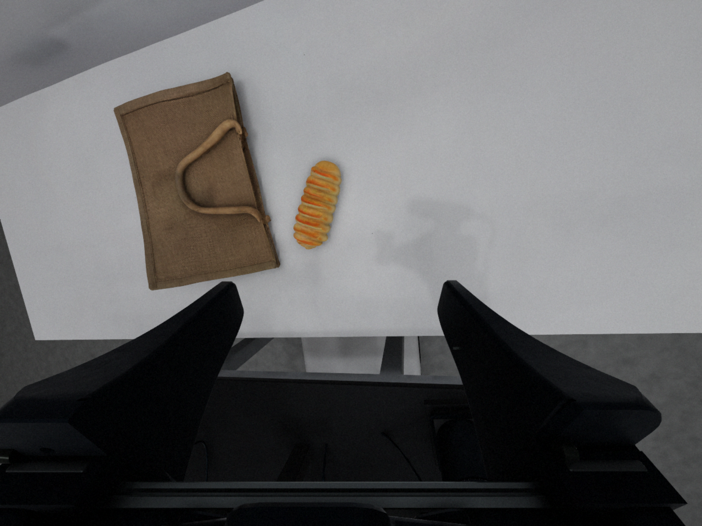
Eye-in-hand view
From the lens, the long bread at x=310, y=237 is about 0.443 m away.
Looking at the brown bag at x=183, y=166 and point x=319, y=508, the one further back is the brown bag at x=183, y=166.
For point x=123, y=375 versus point x=278, y=375, the deeper object is point x=278, y=375.
In this image, the depth of point x=255, y=482 is roughly 0.058 m.
The estimated depth of point x=681, y=434 from the camera is 1.024 m.
The long bread at x=310, y=237 and the brown bag at x=183, y=166 sit about 0.276 m from each other.
